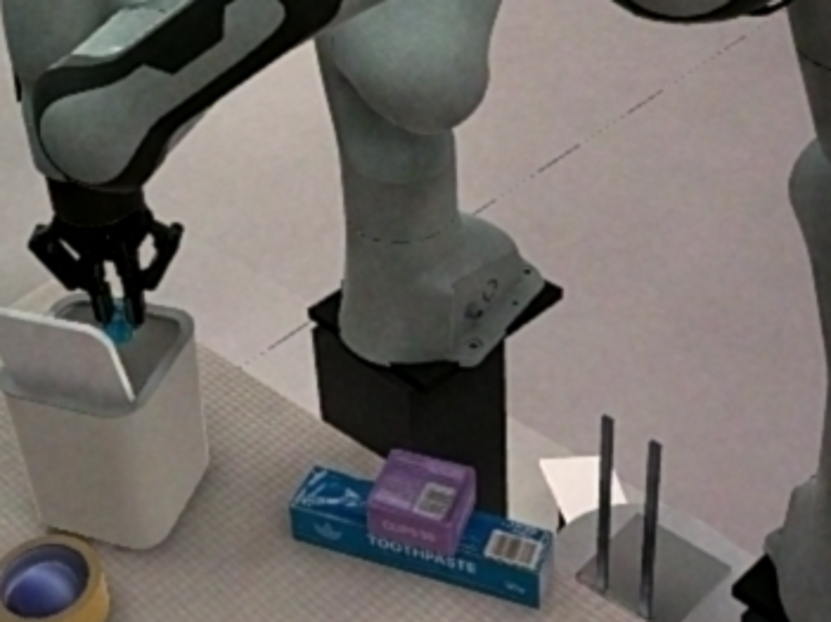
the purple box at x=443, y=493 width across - 82 mm
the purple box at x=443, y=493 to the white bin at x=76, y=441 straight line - 302 mm
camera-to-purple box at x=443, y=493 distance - 1078 mm
